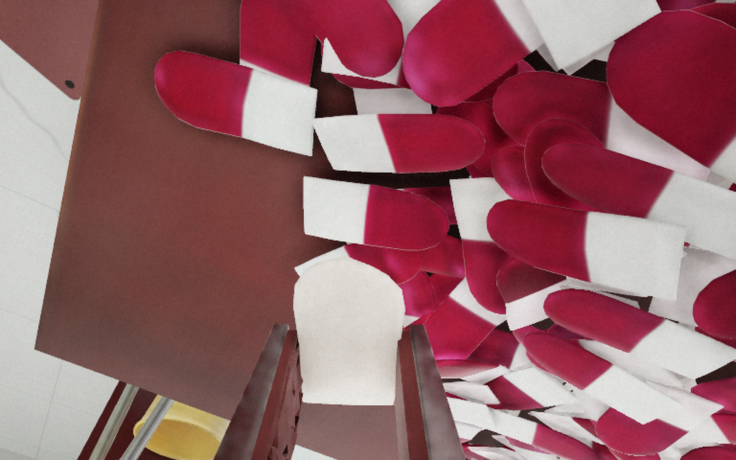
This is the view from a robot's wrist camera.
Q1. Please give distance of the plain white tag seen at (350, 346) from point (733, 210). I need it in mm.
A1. 86 mm

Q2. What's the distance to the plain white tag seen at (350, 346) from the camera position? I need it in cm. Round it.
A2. 11 cm

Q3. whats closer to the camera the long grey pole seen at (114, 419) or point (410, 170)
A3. Point (410, 170)

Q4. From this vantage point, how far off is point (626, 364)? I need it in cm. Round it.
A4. 17 cm

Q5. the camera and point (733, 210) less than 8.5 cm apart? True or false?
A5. False

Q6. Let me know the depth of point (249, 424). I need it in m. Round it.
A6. 0.09 m

